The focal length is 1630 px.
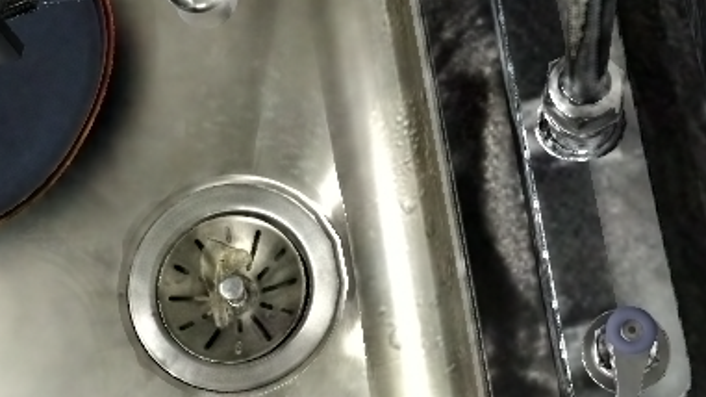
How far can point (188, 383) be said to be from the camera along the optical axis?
2.864 ft

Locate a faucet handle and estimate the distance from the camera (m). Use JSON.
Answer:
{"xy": [640, 329], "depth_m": 0.636}

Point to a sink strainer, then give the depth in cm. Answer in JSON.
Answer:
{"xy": [251, 312], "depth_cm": 90.0}

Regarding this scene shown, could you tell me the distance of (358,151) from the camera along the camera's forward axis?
2.936 ft

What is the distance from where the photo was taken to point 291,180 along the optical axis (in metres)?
0.898

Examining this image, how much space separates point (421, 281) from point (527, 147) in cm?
17.4

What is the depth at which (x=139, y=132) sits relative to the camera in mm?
915

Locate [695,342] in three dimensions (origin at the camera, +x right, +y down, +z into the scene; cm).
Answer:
(14.5, 6.1, 69.9)

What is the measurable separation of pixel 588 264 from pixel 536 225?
30 millimetres

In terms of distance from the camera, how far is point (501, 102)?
0.740m

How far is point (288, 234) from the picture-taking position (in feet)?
2.944

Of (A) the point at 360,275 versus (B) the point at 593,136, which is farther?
(A) the point at 360,275

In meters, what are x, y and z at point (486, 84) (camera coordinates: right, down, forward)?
(0.060, -0.052, 0.743)

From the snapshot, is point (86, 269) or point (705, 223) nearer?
point (705, 223)

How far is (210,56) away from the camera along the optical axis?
92.3 cm

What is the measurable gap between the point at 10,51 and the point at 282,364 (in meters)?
0.261

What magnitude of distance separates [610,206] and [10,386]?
361mm

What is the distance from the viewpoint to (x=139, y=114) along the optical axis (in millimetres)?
918
